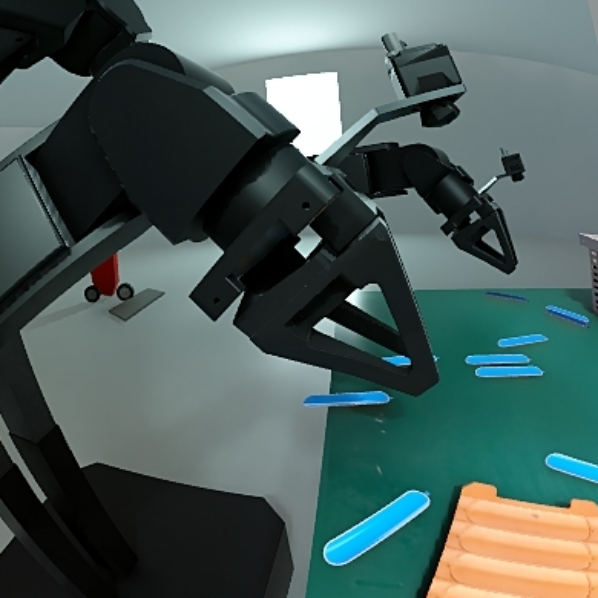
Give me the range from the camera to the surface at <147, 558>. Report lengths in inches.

20.3

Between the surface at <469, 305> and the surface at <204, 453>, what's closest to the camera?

surface at <469, 305>

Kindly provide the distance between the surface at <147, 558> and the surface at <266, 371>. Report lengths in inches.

47.8

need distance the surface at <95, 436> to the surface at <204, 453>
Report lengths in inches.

20.7

